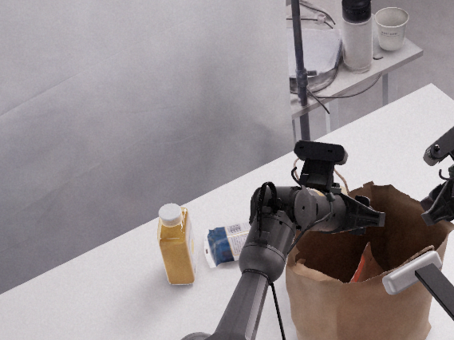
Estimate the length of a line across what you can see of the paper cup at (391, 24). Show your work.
Real span ≈ 10.9 cm
Edge pixels: (391, 7), (391, 50)
Span in the image = 50 - 7 = 43 px
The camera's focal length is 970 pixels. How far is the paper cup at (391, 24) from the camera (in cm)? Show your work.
Depth = focal length * real span / span in the image = 970 * 10.9 / 43 = 245.9 cm
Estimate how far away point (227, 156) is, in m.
2.37
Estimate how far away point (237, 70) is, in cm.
219.0
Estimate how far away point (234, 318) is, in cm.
116.2
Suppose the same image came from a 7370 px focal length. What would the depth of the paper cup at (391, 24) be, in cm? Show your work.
Depth = focal length * real span / span in the image = 7370 * 10.9 / 43 = 1868.2 cm
